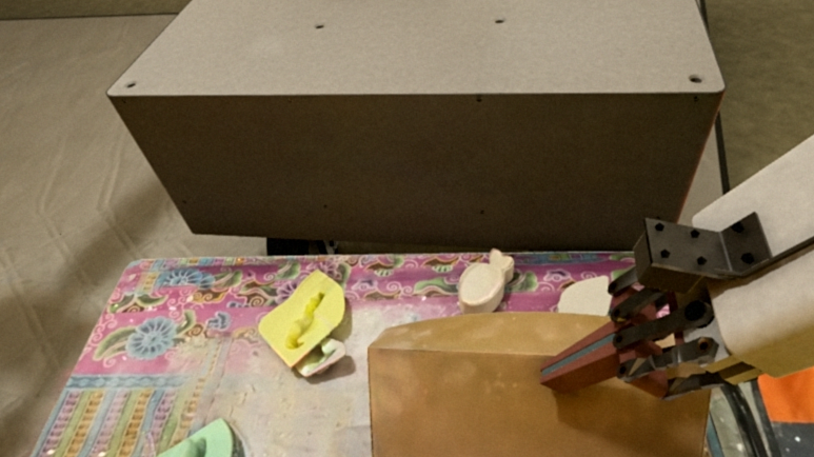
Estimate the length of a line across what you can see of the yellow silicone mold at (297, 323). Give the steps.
True span ≈ 9.0 cm
Endpoints: (271, 348), (339, 286)
Apparent span = √((339 - 271)² + (348 - 286)²) = 92 px
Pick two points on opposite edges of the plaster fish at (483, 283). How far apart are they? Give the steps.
True span ≈ 4.3 cm
Endpoints: (463, 273), (503, 293)
Apparent span = √((503 - 463)² + (293 - 273)²) = 45 px
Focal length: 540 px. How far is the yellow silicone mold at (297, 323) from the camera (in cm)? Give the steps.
Distance = focal length × true span / apparent span = 540 × 9.0 / 92 = 52.8 cm
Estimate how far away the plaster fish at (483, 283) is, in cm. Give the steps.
Distance = focal length × true span / apparent span = 540 × 4.3 / 45 = 51.6 cm
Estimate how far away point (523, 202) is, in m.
0.538
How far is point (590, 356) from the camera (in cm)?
30.5
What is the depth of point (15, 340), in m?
0.827
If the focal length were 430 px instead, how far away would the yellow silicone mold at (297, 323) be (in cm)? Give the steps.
Distance = focal length × true span / apparent span = 430 × 9.0 / 92 = 42.1 cm
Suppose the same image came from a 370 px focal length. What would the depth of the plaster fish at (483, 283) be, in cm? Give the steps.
Distance = focal length × true span / apparent span = 370 × 4.3 / 45 = 35.4 cm
